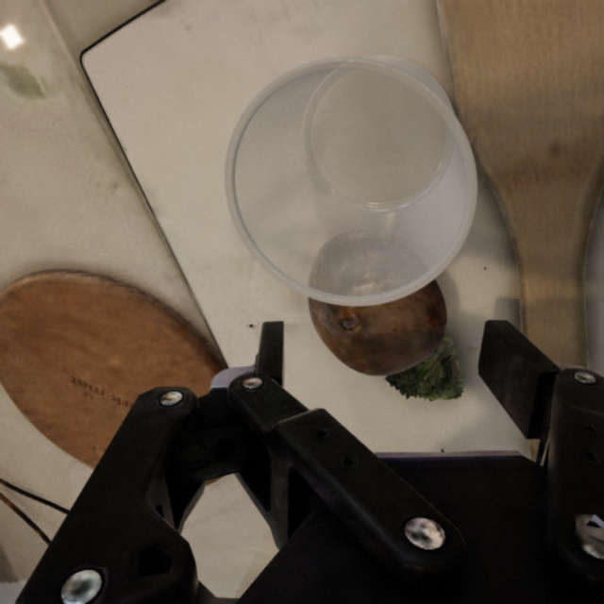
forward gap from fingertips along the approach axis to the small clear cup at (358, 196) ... 0.04 m
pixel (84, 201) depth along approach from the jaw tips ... 0.10 m
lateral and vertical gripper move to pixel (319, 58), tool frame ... left by 0.02 m / up by 0.09 m
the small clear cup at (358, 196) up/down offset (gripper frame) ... up by 0.04 m
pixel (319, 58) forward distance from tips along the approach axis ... 0.04 m
